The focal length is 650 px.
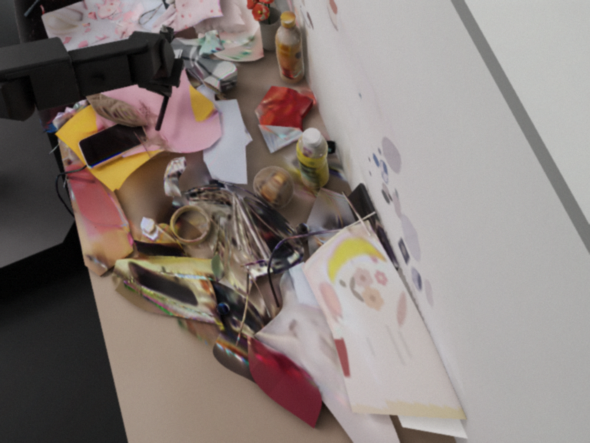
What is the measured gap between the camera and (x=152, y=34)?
1.291 metres

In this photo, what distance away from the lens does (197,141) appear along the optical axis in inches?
58.02

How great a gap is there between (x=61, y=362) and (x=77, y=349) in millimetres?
63

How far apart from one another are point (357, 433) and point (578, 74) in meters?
0.891

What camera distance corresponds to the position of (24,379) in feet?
6.786

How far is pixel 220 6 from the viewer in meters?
1.489

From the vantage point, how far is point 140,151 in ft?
4.797

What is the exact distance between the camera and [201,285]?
137.5cm

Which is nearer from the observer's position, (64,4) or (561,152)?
(561,152)

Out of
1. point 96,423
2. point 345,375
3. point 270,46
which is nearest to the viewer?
point 345,375

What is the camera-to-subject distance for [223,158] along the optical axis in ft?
4.793

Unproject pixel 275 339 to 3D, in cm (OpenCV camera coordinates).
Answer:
(-4.0, 24.0, 131.6)

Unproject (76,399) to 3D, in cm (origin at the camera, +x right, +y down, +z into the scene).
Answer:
(-68.9, 56.0, 204.0)

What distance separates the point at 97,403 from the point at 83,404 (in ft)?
0.151

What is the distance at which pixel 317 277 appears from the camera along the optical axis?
52.20 inches

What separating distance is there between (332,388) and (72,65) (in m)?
0.784

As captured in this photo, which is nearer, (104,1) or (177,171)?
(177,171)
